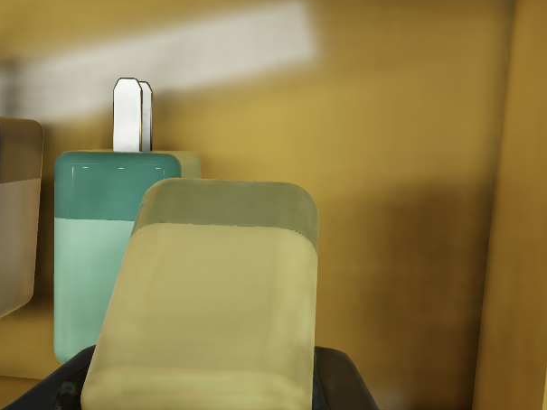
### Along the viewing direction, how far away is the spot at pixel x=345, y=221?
The spot at pixel x=345, y=221 sits about 24cm away.

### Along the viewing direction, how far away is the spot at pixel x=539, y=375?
The spot at pixel x=539, y=375 sits about 17cm away.

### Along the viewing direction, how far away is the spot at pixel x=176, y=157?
The spot at pixel x=176, y=157 sits about 20cm away.

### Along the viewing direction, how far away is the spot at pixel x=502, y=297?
The spot at pixel x=502, y=297 sits about 21cm away.

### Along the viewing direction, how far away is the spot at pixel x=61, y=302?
The spot at pixel x=61, y=302 sits about 20cm away.

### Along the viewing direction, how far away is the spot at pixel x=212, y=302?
The spot at pixel x=212, y=302 sits about 12cm away.

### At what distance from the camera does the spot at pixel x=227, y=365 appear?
The camera is 11cm from the spot at pixel x=227, y=365.

